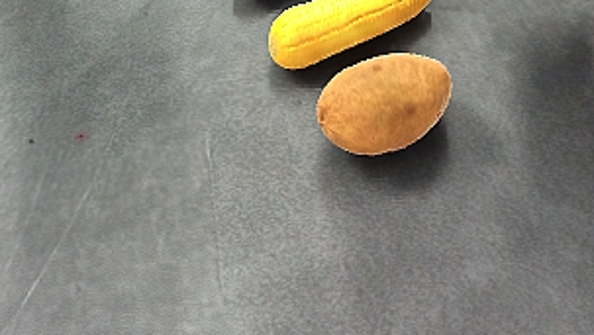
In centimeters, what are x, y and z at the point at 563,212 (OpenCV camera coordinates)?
(16.1, 2.7, 49.6)

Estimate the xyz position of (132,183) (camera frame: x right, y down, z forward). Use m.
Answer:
(-0.112, 0.011, 0.529)

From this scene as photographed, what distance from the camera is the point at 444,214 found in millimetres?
500

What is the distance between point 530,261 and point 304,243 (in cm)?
13.2

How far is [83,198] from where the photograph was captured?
0.52 metres

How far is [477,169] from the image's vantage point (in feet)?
1.70

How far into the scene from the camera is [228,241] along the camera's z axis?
19.52 inches

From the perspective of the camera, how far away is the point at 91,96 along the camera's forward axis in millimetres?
581

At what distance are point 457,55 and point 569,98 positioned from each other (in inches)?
3.24

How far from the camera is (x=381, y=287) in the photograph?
471mm

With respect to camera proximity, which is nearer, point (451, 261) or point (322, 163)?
point (451, 261)

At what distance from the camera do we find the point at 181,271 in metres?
0.48

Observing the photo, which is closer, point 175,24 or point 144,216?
point 144,216

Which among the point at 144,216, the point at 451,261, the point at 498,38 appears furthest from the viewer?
the point at 498,38

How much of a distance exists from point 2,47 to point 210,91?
18.4 cm

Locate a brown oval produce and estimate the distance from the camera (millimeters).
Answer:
[357,116], 492 millimeters

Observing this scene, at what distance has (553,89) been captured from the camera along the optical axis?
557mm

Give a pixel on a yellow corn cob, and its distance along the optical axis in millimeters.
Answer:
(293, 28), 553 millimeters

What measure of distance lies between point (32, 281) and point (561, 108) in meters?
0.36
